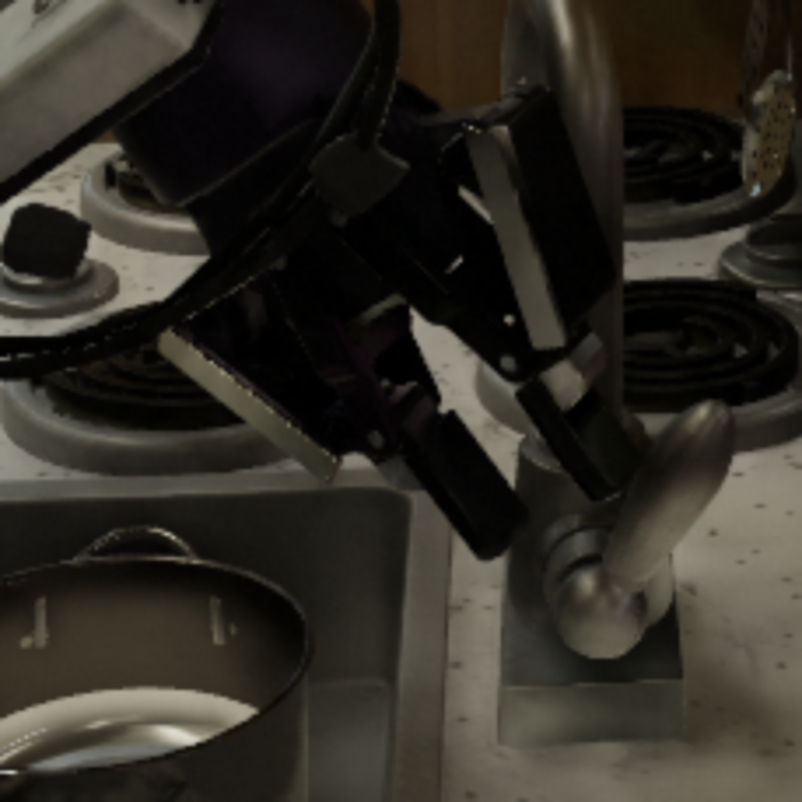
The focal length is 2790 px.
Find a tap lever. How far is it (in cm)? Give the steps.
Location: (677, 488)
Edge pixels: (570, 643), (699, 402)
Span in the image = sqrt((699 - 570)**2 + (643 - 402)**2) = 273 px
Physical span ~ 7.4 cm
Depth = focal length * physical span / span in the image = 2790 * 7.4 / 273 = 75.6 cm
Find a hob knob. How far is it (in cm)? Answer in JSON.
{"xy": [786, 229], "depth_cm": 107.2}
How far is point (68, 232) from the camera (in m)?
0.62
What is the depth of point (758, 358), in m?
0.96
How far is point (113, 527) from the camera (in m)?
0.91
